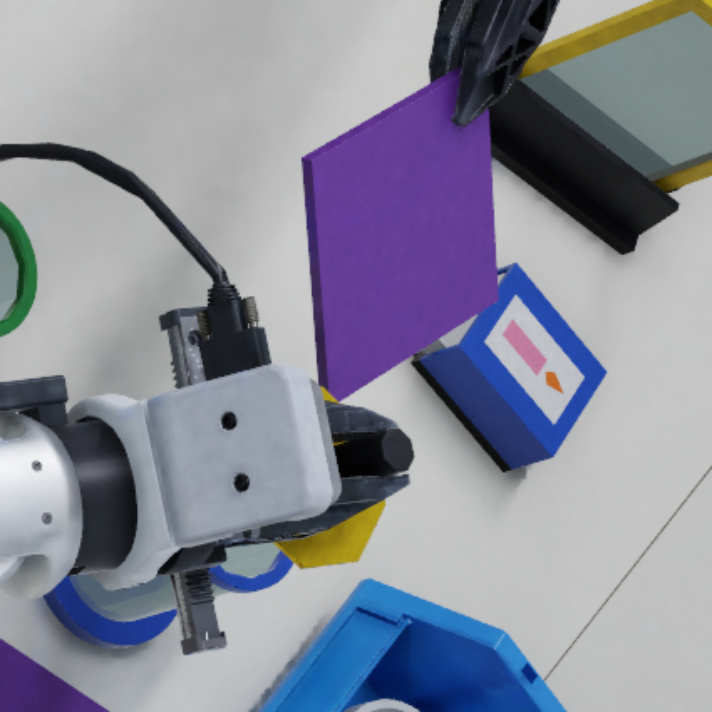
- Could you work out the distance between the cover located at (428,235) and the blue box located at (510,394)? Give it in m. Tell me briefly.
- Straight line: 0.24 metres.
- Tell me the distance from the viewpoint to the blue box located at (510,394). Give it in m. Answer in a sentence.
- The blue box located at (510,394) sits about 1.80 metres away.
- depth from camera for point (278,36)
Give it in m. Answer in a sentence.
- It's 1.80 metres away.
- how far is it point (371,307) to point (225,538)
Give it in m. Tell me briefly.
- roughly 0.16 metres
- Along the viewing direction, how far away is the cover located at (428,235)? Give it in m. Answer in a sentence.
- It's about 1.57 metres away.
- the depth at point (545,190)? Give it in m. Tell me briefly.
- Estimated at 1.88 metres.
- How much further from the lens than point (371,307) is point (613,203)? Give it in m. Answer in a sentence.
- My estimate is 0.34 metres.
